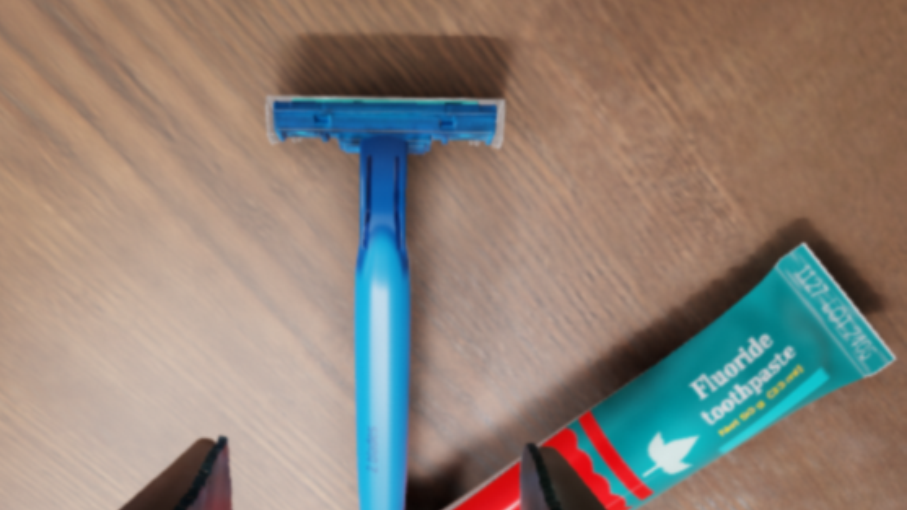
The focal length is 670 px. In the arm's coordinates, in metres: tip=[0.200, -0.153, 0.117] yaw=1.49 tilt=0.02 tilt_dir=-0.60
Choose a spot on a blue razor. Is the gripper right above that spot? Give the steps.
Blue razor: pixel (381, 199)
Going straight down, the gripper lands at: (378, 336)
Offset right in the image ≈ 0.000 m
Offset up in the image ≈ 0.029 m
Image right, in the arm's axes = (cos(yaw), sin(yaw)) = (cos(1.49), sin(1.49)) = (0.081, 0.997)
Image up, in the arm's axes = (-sin(yaw), cos(yaw)) = (-0.997, 0.081)
Move = offset right × image right + offset up × image up = 0.000 × (0.081, 0.997) + 0.029 × (-0.997, 0.081) = (-0.029, 0.002) m
Goal = tip + move = (0.200, -0.153) + (-0.029, 0.002) = (0.171, -0.151) m
Distance to move = √((-0.029)² + 0.002²) = 0.029 m
Lined up (within 0.02 m)? 0.029 ≥ 0.02, so no
